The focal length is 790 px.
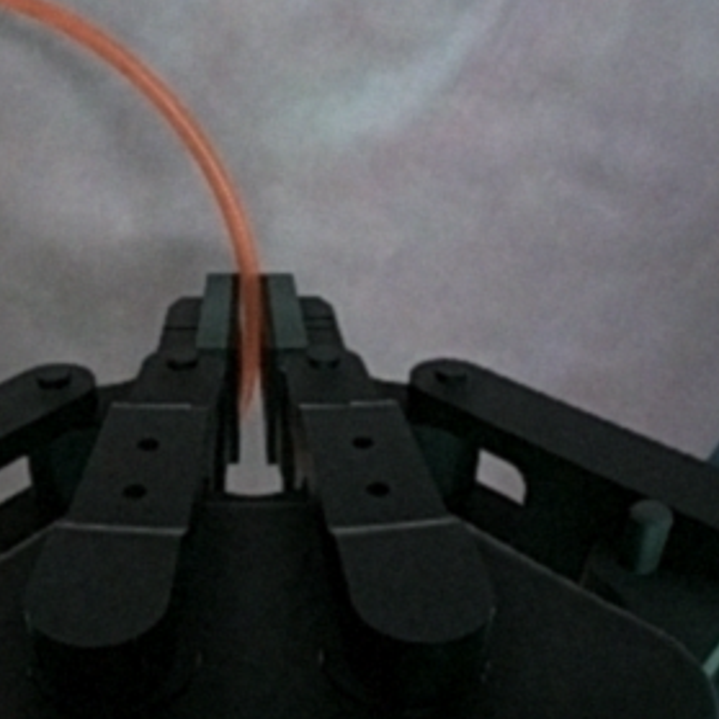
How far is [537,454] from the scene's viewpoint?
0.326 ft

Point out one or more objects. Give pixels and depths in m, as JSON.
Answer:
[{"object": "orange ring", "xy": [130, 63], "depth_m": 0.131}]

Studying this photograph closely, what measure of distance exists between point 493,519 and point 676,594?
3.6 cm

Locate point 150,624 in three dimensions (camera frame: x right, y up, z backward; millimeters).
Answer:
(-16, -21, -59)

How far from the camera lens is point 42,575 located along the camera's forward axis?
6.2 cm

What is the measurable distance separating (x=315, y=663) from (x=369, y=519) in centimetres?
1.6

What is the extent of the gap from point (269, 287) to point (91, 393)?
0.05 m

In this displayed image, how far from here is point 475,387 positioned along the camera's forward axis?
112 mm

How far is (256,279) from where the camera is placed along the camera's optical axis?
0.507 feet

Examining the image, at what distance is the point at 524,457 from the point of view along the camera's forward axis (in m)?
0.10

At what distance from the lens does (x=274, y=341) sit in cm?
12.6

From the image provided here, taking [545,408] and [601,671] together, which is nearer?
[601,671]

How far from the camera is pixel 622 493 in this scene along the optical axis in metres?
0.09

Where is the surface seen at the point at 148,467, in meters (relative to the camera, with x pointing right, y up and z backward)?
(-0.022, -0.012, -0.082)

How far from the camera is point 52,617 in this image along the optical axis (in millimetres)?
58

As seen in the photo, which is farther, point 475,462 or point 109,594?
point 475,462

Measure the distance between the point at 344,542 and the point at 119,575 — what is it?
0.02m
